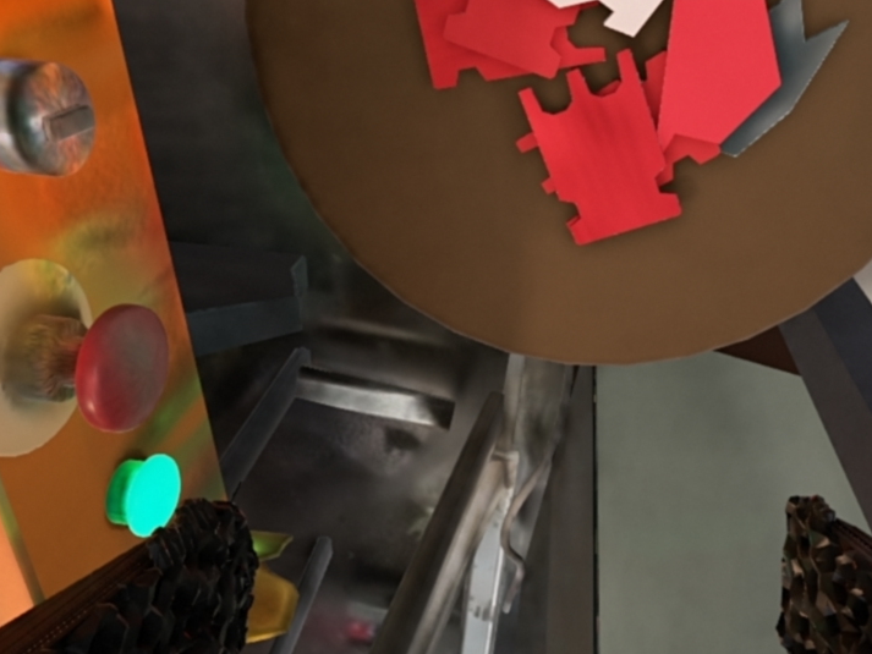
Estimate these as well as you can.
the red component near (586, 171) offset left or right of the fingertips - right 1.3 inches
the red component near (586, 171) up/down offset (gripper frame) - down 0.8 inches
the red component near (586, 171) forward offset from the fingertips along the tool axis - 9.7 inches
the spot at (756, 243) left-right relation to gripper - right
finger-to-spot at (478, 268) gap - 10.7 inches
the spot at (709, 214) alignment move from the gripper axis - right 3.6 inches and down 1.6 inches
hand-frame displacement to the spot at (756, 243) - right 4.5 inches, down 2.1 inches and forward 9.8 inches
